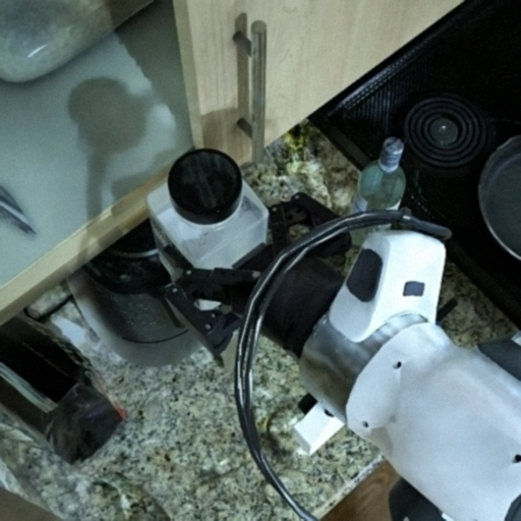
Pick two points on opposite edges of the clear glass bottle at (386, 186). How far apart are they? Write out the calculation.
Actual span: about 7.4 cm
Edges: (358, 180), (403, 191)
Span in the image = sqrt((403 - 358)^2 + (191 - 180)^2) = 46 px
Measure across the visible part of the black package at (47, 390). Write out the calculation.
Actual span: about 14.8 cm
Edges: (20, 425), (80, 350)
Span in the image = sqrt((80 - 20)^2 + (425 - 350)^2) = 96 px
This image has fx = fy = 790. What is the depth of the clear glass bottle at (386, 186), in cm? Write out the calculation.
Distance = focal length * actual span / span in the image = 790 * 7.4 / 46 = 127.1 cm
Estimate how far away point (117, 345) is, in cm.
125.2
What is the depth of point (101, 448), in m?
1.302
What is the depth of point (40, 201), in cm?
74.4
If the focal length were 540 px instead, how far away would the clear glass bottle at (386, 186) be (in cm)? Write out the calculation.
Distance = focal length * actual span / span in the image = 540 * 7.4 / 46 = 86.9 cm
